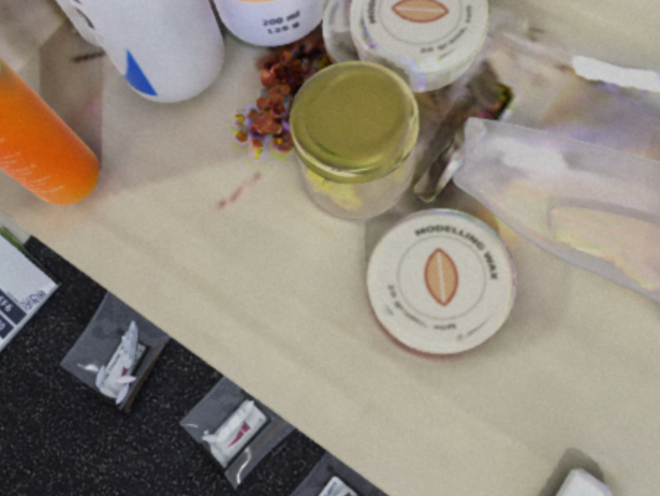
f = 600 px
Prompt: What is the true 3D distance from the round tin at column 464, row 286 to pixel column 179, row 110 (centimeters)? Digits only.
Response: 14

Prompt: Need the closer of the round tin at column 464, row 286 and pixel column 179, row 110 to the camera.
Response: round tin at column 464, row 286

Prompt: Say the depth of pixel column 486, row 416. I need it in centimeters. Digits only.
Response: 21

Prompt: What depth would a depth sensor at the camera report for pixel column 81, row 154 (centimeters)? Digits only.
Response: 24

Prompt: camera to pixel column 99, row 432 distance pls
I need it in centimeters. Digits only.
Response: 55

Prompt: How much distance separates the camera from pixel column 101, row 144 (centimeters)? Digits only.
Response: 26

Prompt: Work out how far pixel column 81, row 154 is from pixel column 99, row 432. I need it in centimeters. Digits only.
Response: 39

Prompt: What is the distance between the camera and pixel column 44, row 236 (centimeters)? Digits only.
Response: 25

